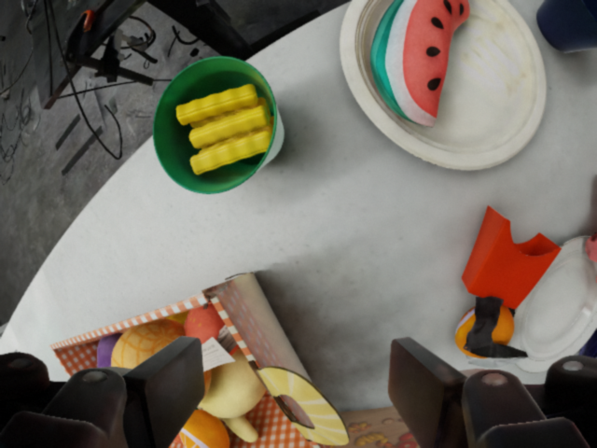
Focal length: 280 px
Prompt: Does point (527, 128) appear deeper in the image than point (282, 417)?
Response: no

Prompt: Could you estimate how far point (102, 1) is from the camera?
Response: 26.9 cm

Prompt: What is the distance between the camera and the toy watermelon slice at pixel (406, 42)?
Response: 14.4 cm

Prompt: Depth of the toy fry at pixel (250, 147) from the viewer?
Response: 16.3 cm

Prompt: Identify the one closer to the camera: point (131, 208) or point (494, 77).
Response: point (494, 77)

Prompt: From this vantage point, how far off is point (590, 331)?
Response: 17.7 cm

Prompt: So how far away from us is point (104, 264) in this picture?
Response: 28.3 cm

